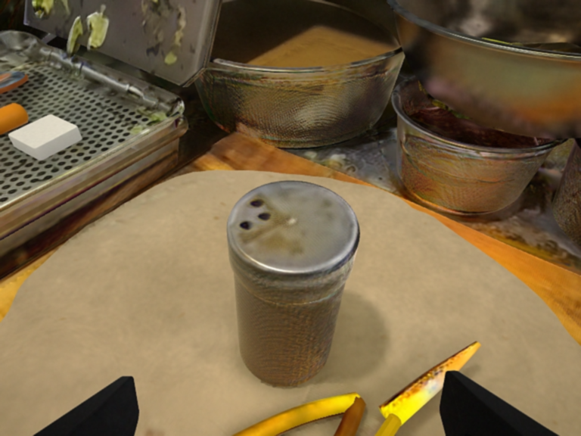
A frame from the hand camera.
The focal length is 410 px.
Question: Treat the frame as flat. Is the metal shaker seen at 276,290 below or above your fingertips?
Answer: In the frame, the metal shaker seen at 276,290 is above the fingertips.

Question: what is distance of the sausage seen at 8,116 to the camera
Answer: About 38.1 cm from the camera.

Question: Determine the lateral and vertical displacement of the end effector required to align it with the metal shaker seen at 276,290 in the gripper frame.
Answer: The alignment correction needed for the metal shaker seen at 276,290 in gripper coordinates is 0.5 cm left and 1.1 cm down.

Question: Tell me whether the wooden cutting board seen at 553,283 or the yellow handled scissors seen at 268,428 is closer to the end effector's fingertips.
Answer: The yellow handled scissors are nearer.

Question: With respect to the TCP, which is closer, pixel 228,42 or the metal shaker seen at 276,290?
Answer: The closer one is the metal shaker seen at 276,290.

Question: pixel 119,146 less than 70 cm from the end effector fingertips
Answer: Yes.

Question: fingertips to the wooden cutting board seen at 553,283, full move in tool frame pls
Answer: Measured from the fingertips in gripper coordinates, the wooden cutting board seen at 553,283 lies 20.3 cm right, 7.7 cm down and 18.9 cm forward.

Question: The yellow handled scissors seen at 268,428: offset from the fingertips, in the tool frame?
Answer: The fingertips will meet the yellow handled scissors seen at 268,428 after a gripper-frame move of 1.1 cm left, 10.5 cm down and 8.3 cm forward.

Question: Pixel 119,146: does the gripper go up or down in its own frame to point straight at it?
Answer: To aim directly at pixel 119,146, the end effector must shift, in its own frame, up.

